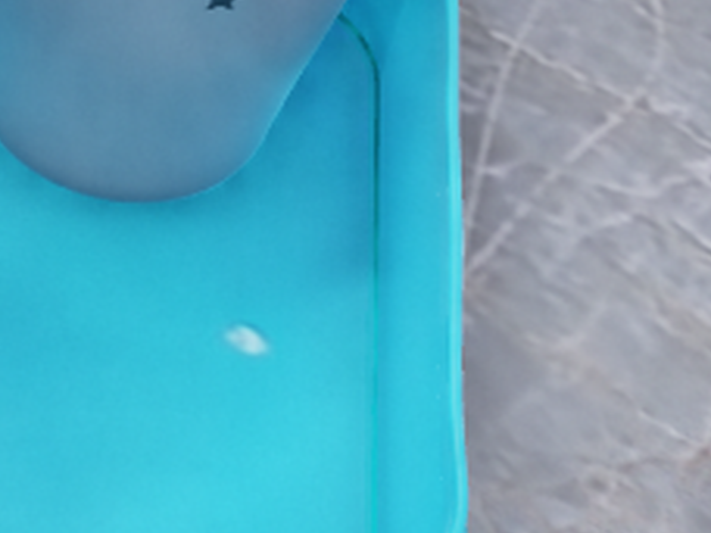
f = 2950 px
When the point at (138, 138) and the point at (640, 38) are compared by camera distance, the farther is the point at (640, 38).
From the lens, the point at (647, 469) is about 46.0 centimeters away.
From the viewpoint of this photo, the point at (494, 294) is 47.7 centimeters away.
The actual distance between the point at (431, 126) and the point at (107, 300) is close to 5.7 centimeters.
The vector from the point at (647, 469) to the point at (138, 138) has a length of 9.4 centimeters.
